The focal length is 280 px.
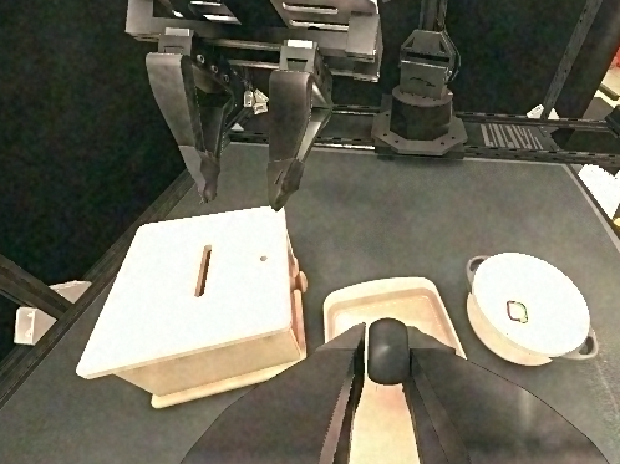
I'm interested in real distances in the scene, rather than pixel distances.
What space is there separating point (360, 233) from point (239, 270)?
0.700 ft

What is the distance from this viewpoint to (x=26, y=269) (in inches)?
15.41

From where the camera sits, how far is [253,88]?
2.430ft

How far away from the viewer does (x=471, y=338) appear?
0.308m

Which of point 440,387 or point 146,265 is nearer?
point 440,387

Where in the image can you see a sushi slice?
(517, 322)

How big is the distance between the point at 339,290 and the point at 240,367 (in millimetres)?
131

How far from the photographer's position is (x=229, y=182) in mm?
576

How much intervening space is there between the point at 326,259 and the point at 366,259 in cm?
5.8

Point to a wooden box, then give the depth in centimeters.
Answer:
(187,321), 26.4 centimeters

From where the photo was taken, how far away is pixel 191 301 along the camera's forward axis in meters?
0.277

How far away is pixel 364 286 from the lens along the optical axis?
364 millimetres

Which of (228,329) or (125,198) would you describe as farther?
(125,198)

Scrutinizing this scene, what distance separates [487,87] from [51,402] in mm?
915

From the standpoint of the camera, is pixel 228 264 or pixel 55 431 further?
pixel 55 431

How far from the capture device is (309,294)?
0.388 m

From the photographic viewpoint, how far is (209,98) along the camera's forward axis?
21.0 cm

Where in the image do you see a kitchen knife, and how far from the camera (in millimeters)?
(385, 358), 79 millimeters

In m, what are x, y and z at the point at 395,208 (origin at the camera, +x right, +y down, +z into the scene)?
(0.155, -0.043, 0.468)

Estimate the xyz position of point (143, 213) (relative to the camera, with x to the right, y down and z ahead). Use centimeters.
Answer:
(-24.1, -3.5, 51.5)
